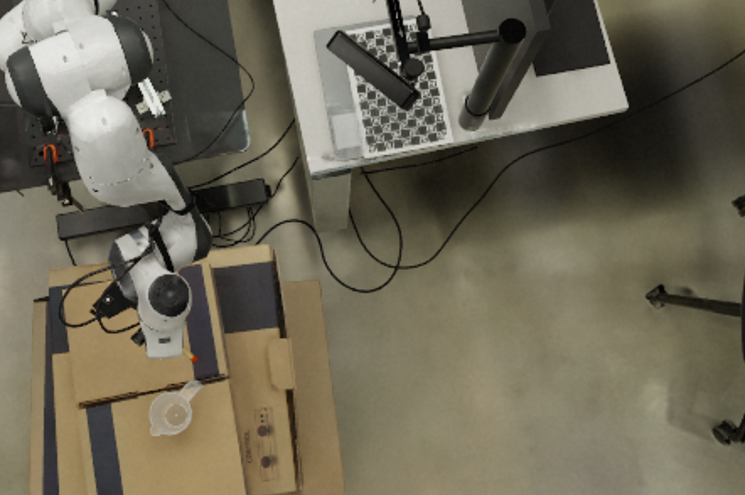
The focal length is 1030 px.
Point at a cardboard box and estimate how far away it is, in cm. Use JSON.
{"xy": [117, 467], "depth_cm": 209.3}
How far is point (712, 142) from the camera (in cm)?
300.3
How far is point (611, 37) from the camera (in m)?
3.087
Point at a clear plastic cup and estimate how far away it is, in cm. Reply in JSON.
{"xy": [174, 408], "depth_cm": 212.3}
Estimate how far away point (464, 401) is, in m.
2.820
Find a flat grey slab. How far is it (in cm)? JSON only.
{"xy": [331, 68], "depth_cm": 229.0}
